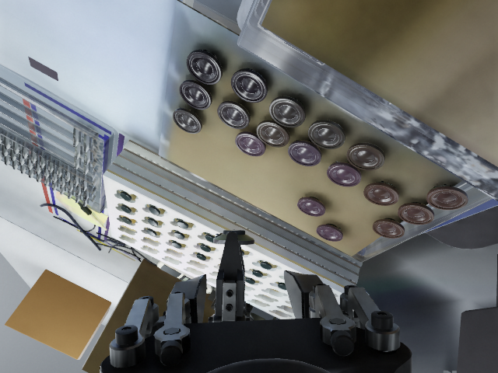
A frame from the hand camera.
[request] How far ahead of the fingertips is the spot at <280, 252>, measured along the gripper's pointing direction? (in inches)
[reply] 12in
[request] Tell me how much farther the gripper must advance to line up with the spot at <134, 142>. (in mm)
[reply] 336mm
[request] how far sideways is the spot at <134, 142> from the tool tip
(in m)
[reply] Left by 0.15m
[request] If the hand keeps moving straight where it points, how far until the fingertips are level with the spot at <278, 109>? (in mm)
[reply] 102mm
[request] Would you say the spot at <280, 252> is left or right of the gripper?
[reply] Right
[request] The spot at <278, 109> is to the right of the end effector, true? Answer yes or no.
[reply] Yes
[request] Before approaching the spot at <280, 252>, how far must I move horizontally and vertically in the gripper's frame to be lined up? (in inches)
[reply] Right by 2in / down by 2in
